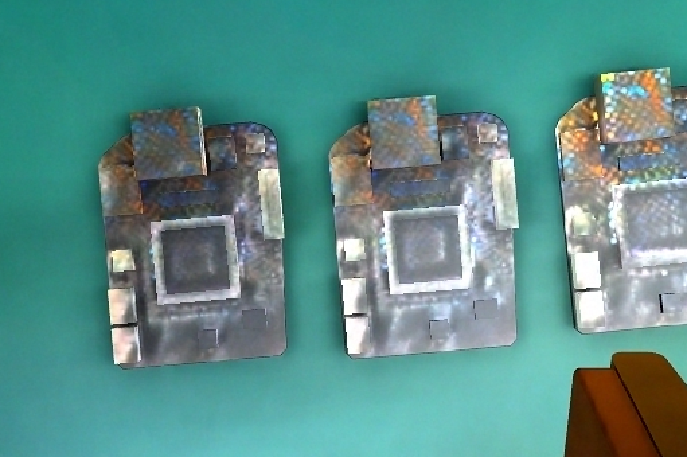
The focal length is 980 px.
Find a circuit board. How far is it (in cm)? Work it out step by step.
Position in the image: (651, 270)
Endpoints: (643, 70), (669, 325)
Size in the image = √((669 − 643)² + (325 − 70)²) = 256 px
Actual size ≈ 5.5 cm
Depth = focal length × actual size ÷ size in the image = 980 × 5.5 ÷ 256 = 21.1 cm
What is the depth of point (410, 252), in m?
0.212
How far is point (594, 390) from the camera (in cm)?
7.5
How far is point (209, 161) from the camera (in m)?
0.214
